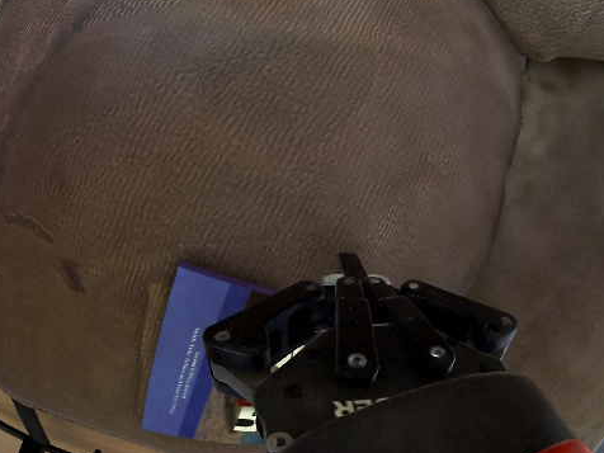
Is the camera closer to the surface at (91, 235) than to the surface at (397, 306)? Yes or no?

no

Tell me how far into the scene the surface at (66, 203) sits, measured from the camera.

11.2 centimetres

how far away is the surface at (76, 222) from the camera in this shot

11.7 centimetres

